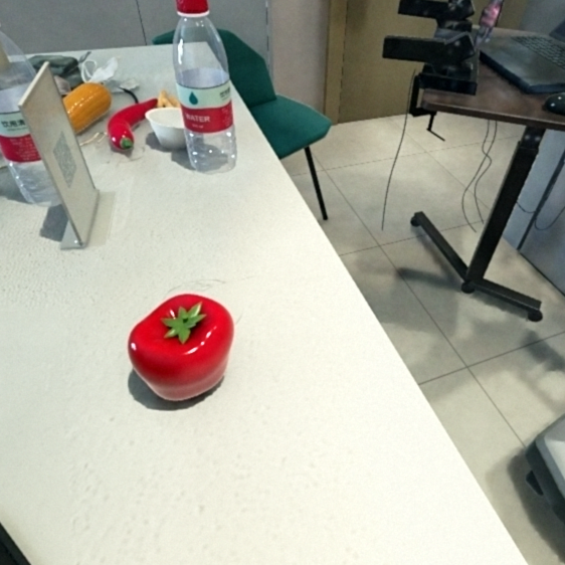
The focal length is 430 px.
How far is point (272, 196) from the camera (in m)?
0.539
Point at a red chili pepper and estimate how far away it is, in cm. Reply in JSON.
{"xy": [116, 127], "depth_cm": 58.9}
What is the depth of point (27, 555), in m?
0.259
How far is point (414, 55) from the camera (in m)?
0.922
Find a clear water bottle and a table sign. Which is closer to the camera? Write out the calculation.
Clear water bottle: pixel (214, 118), depth ~ 51.2 cm
Table sign: pixel (66, 163), depth ~ 43.3 cm
Depths: 43.3 < 51.2
Answer: table sign
